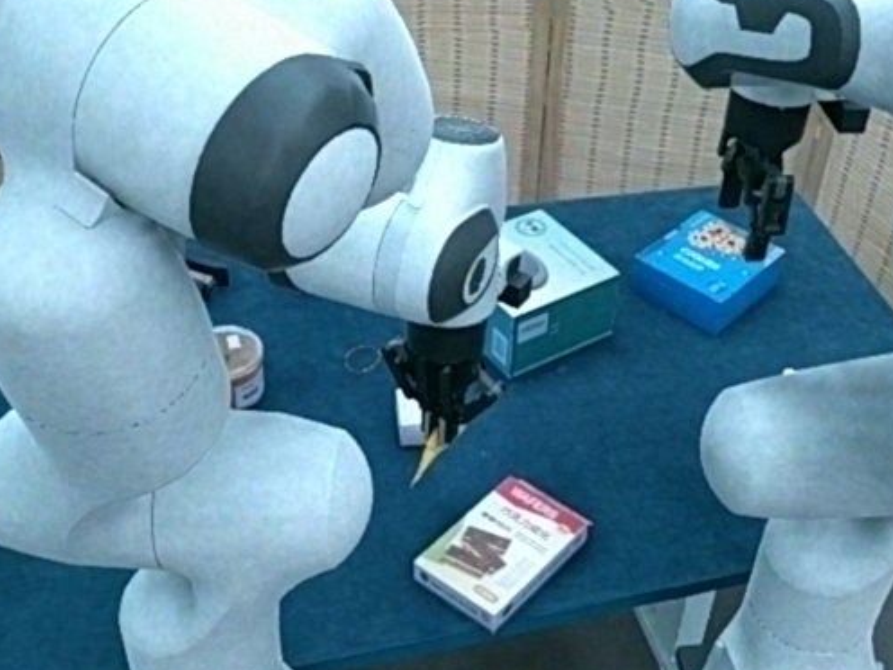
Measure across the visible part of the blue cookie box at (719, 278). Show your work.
Physical span ≈ 15.9 cm
Opposite edges: (653, 245), (759, 298)
Span in the image = √((759 − 653)² + (298 − 245)²) = 119 px
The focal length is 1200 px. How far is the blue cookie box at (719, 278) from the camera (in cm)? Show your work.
Depth = focal length × physical span ÷ span in the image = 1200 × 15.9 ÷ 119 = 160.3 cm
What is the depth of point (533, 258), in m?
1.467
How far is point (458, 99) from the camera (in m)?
2.091
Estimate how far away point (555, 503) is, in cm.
125.8
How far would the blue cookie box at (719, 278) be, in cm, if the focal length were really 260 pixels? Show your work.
Depth = focal length × physical span ÷ span in the image = 260 × 15.9 ÷ 119 = 34.7 cm
